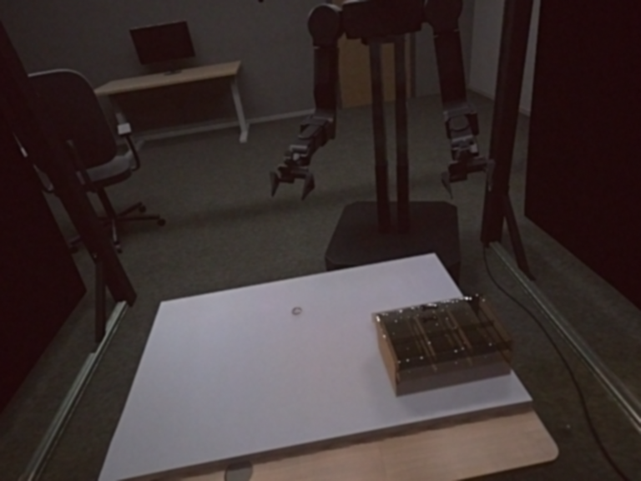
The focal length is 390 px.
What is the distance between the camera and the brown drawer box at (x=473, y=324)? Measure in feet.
2.5 ft.

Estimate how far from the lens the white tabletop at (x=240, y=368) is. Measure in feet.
Maybe 2.9 ft.

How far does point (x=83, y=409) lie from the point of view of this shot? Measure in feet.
5.2 ft or so.

